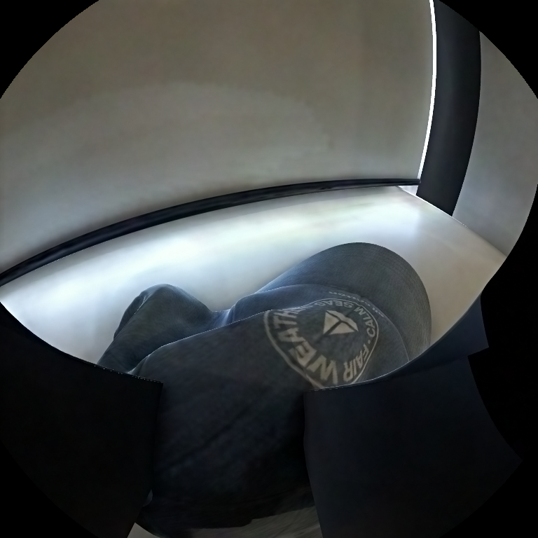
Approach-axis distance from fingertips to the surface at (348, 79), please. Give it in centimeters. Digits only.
18.1
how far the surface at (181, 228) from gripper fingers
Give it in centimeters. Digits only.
25.2
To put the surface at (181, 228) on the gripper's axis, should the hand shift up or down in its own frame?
up
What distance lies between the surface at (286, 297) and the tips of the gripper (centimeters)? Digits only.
6.7
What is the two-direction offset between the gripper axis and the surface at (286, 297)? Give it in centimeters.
right: 2.1 / up: 2.7
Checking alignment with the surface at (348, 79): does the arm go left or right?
right
